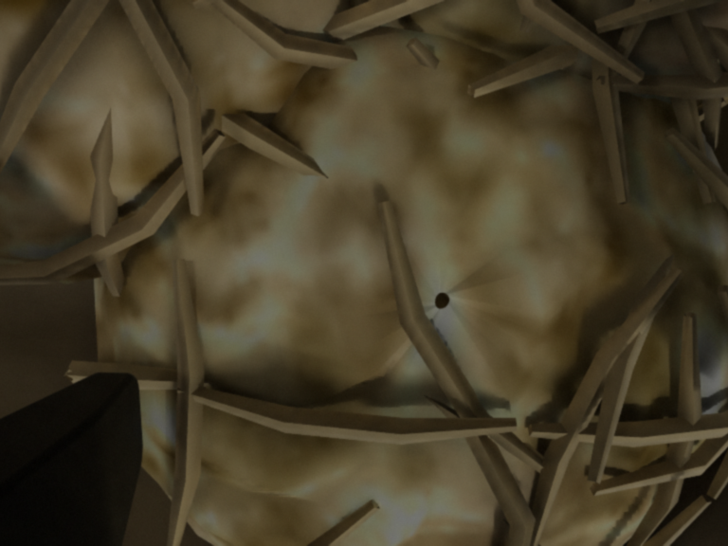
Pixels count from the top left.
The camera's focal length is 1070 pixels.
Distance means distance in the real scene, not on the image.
Please compute the straight-line distance between the spot at (116, 310) and the spot at (261, 133). Use a full sentence.
Measured in 3D, the distance from the spot at (116, 310) to the spot at (261, 133) is 2.7 centimeters.
Guess how far the spot at (261, 133) is from the lens. Use a full sentence.
The depth of the spot at (261, 133) is 11.1 centimeters.
distance from camera to the spot at (256, 277)? Use a full sentence.
The spot at (256, 277) is at a depth of 11.3 centimeters.
how far away is the spot at (228, 132) from the camera in this shot
Use a full sentence.
The spot at (228, 132) appears at a camera distance of 11.3 centimeters.
Checking: how far is the spot at (116, 310) from my camera right now? Use a full sentence.
The spot at (116, 310) lies at roughly 12.1 centimeters from the camera.
